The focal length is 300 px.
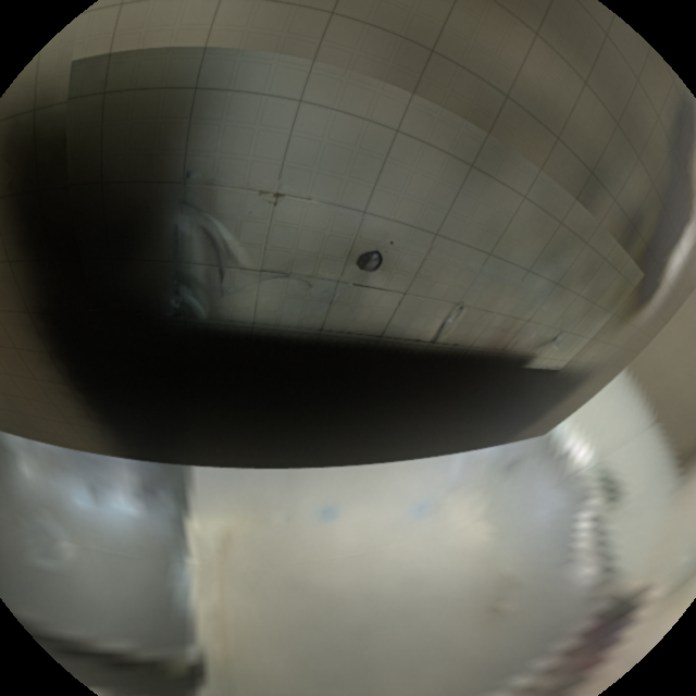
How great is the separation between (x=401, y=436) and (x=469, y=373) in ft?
1.609

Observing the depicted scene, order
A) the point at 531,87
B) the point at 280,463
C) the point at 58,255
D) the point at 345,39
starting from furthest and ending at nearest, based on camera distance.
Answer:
1. the point at 280,463
2. the point at 58,255
3. the point at 531,87
4. the point at 345,39

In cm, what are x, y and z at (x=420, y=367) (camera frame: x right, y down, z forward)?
(22.3, 5.9, 89.0)

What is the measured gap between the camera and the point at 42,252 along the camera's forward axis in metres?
0.352

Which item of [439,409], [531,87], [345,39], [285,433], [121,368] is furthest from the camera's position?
[439,409]

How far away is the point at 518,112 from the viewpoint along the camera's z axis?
0.347 m

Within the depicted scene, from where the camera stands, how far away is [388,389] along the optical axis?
3.143 feet

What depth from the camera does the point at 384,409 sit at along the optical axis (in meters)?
1.060

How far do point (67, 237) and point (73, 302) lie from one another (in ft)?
0.577

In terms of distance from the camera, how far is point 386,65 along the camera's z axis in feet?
0.949

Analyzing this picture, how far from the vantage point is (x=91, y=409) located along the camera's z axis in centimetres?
76.4

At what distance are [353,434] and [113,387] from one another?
92.0 centimetres

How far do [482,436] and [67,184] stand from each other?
204.4cm

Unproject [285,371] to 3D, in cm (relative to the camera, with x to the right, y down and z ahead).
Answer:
(-17.0, 6.3, 78.7)

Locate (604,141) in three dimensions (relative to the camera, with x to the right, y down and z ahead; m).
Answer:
(0.584, -0.470, 0.369)

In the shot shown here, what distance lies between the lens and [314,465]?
4.658ft

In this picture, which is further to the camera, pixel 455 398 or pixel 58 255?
pixel 455 398

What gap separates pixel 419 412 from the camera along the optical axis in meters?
1.143

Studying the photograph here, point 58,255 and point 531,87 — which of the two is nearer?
point 531,87

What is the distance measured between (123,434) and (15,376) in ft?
1.682

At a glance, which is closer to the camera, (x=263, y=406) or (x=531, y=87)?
(x=531, y=87)

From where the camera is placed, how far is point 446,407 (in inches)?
45.67

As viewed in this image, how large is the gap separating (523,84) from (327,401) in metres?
0.981
